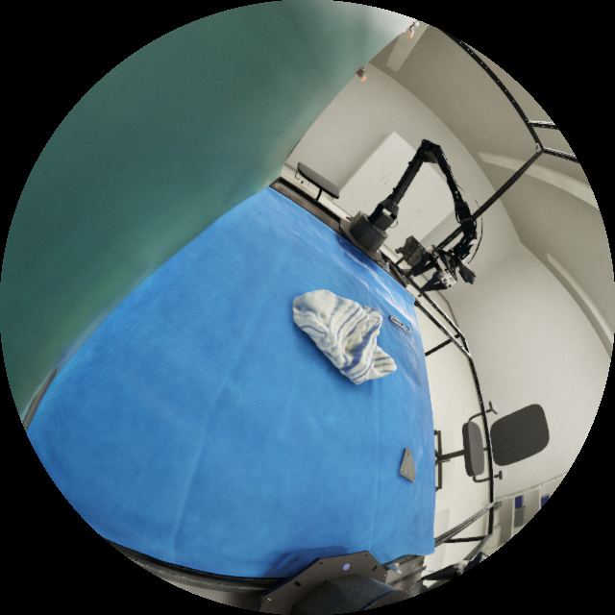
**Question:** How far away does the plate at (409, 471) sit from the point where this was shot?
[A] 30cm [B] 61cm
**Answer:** [A] 30cm

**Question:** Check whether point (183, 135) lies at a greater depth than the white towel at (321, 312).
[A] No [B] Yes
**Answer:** [A] No

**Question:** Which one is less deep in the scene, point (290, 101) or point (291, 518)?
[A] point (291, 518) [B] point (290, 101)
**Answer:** [A] point (291, 518)

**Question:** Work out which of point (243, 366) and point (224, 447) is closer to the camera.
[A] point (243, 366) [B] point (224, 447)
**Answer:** [B] point (224, 447)

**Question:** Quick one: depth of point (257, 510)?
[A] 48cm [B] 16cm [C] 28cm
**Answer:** [B] 16cm

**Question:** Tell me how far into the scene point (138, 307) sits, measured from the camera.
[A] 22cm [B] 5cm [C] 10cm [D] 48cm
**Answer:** [A] 22cm

